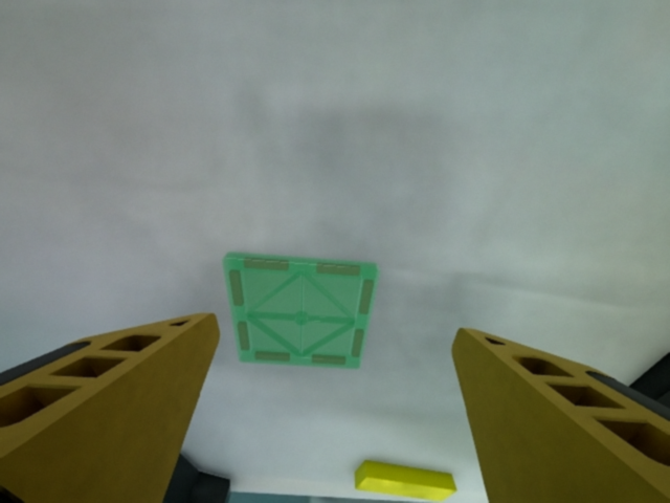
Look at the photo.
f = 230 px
### The green magnetic tile at pixel 313,314 nearer to the lens than point 481,204? Return a boolean.
False

### Please tell me the depth of point 217,336 as seen from the camera.
From the lens, point 217,336 is about 95 mm away.

### What's the z-distance of the yellow block at pixel 421,478 from the camera?
The distance between the camera and the yellow block at pixel 421,478 comes out to 218 mm.

### how far away is point 387,286 from the camera in this shot
The camera sees point 387,286 at a depth of 123 mm.

